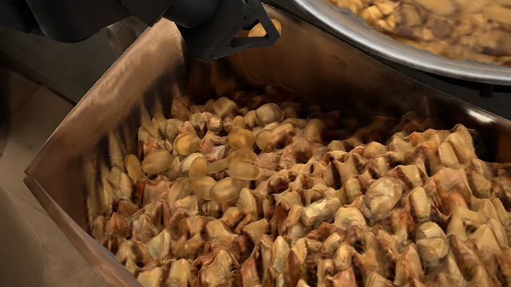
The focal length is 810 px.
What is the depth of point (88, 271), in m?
1.228
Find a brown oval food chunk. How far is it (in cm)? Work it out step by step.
Location: (134, 172)
Endpoints: (129, 154), (137, 180)
Apparent span = sqrt((137 - 129)^2 + (180 - 154)^2) = 27 px
Real span: about 3.0 cm
Distance = focal length * real span / apparent span = 810 * 3.0 / 27 = 90.0 cm
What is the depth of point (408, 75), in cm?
94.5
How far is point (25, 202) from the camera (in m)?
1.315
